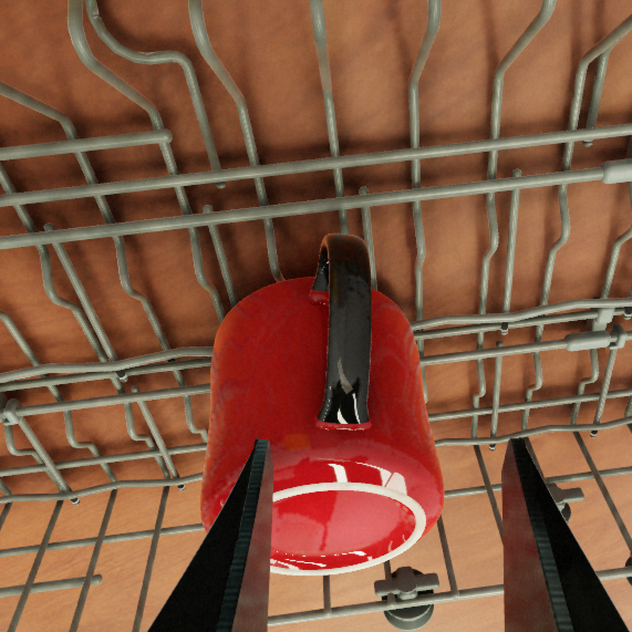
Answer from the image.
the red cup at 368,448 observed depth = 162 millimetres
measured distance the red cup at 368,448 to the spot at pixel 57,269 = 153 millimetres
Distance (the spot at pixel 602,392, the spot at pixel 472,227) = 122 millimetres
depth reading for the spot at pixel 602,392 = 270 millimetres
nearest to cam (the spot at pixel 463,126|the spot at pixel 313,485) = The spot at pixel 313,485
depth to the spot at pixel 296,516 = 181 millimetres
